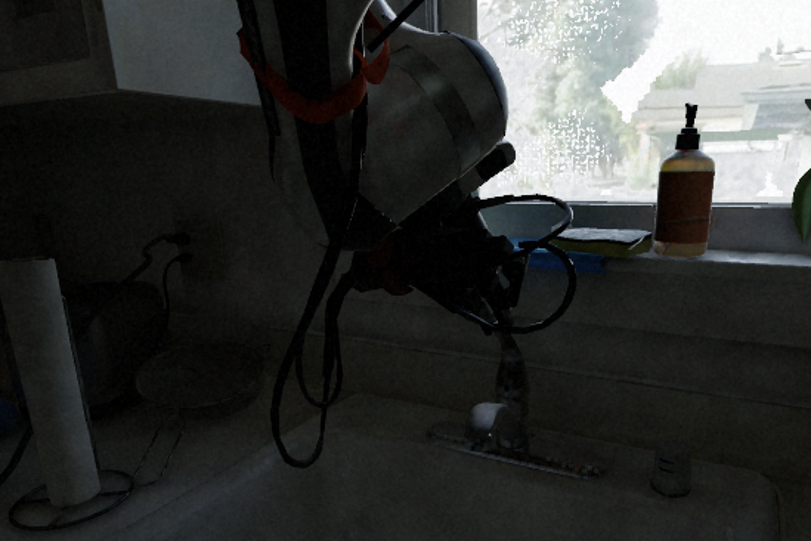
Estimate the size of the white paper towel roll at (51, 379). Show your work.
Actual span ≈ 28.5 cm
Endpoints: (22, 257), (82, 502)
Span in pixels = √((82 - 22)² + (502 - 257)²) = 252 px
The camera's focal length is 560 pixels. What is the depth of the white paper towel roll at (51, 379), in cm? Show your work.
Depth = focal length × actual span / span in pixels = 560 × 28.5 / 252 = 63.3 cm
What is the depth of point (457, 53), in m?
0.376
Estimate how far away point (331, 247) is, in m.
0.333
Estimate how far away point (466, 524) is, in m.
0.761
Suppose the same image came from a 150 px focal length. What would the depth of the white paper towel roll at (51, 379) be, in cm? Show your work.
Depth = focal length × actual span / span in pixels = 150 × 28.5 / 252 = 17.0 cm
